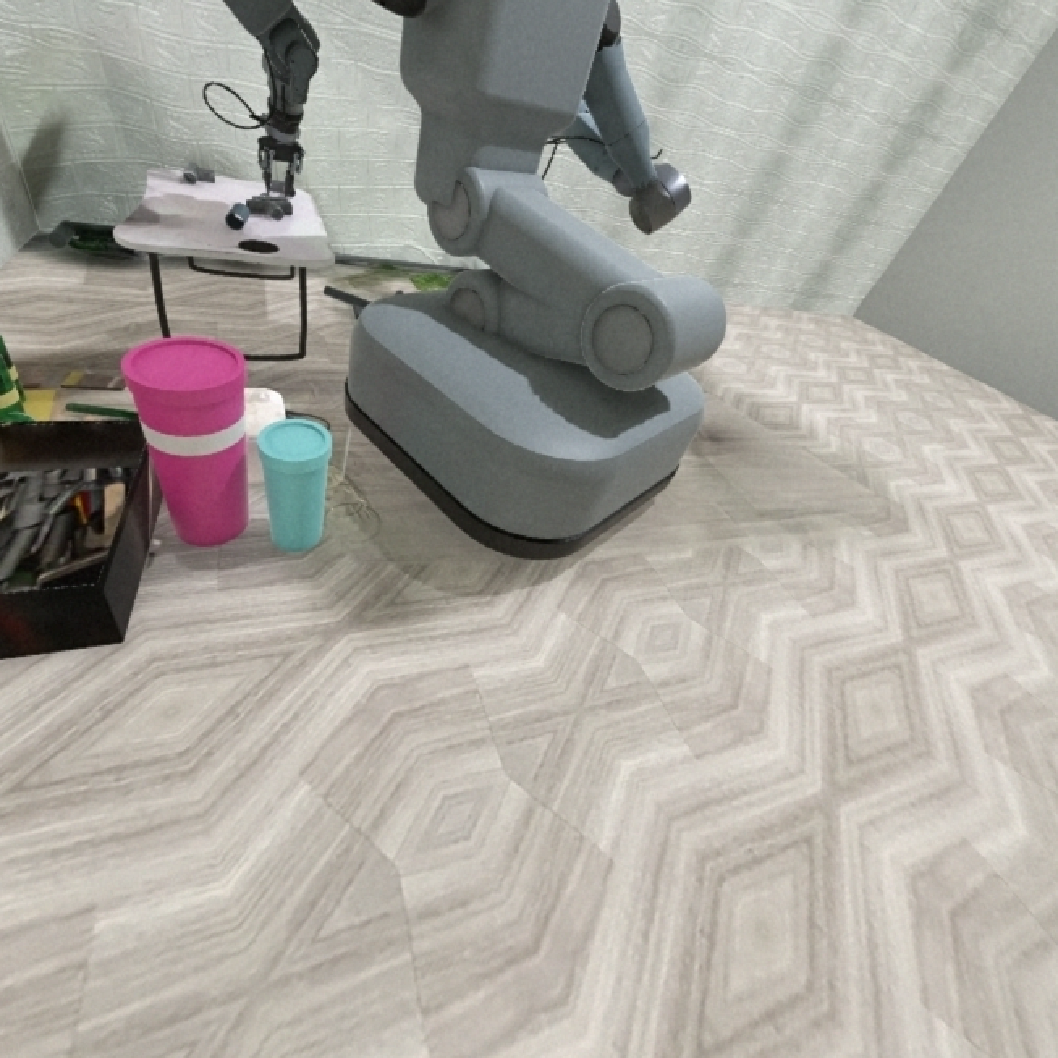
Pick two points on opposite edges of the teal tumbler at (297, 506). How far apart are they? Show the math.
Physical span ≈ 7.8 cm
Opposite edges: (267, 507), (323, 506)
Span in pixels = sqrt((323 - 267)^2 + (507 - 506)^2) = 56 px
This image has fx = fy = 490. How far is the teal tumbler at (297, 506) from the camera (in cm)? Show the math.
Distance = focal length * physical span / span in pixels = 490 * 7.8 / 56 = 68.2 cm
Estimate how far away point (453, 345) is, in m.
0.828
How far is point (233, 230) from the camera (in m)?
1.063
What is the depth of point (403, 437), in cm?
84.5
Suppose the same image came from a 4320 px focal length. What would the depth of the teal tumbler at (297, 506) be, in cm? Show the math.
Distance = focal length * physical span / span in pixels = 4320 * 7.8 / 56 = 601.7 cm
